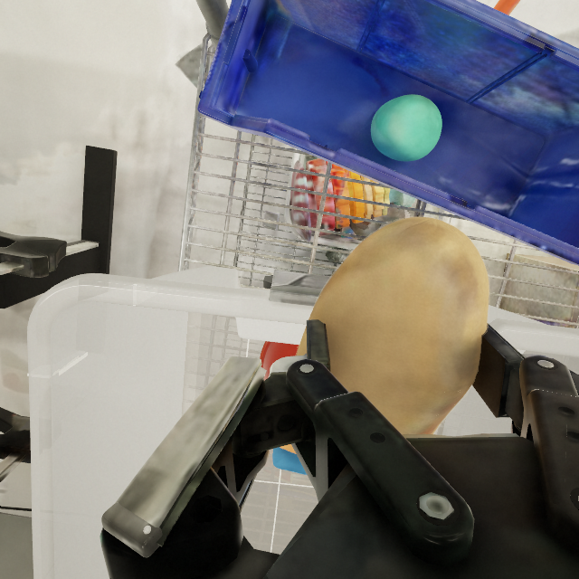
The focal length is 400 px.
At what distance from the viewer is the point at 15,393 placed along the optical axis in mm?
1297

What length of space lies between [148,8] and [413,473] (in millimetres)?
1291

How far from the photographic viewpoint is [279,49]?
0.415 m

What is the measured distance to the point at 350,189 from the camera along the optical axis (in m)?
0.790

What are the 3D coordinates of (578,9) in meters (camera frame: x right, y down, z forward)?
(0.744, -0.720, 1.036)

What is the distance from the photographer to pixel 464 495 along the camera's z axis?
0.076 meters

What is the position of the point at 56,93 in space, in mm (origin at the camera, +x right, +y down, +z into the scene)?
(-631, -530, 1090)

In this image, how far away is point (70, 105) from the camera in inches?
43.19

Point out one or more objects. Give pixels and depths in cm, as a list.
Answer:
- green ball (413, 129): 37.4 cm

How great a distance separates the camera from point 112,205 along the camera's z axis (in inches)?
43.35

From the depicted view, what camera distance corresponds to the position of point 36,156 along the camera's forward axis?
1129 mm

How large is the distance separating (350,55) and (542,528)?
1.470ft

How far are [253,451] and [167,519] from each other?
4.8 centimetres

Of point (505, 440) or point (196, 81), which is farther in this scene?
point (196, 81)

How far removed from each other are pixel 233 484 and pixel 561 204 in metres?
0.404

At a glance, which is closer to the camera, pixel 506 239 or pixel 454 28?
pixel 454 28

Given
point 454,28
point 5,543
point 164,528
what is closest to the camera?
point 164,528

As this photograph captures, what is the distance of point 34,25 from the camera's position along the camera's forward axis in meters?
1.053
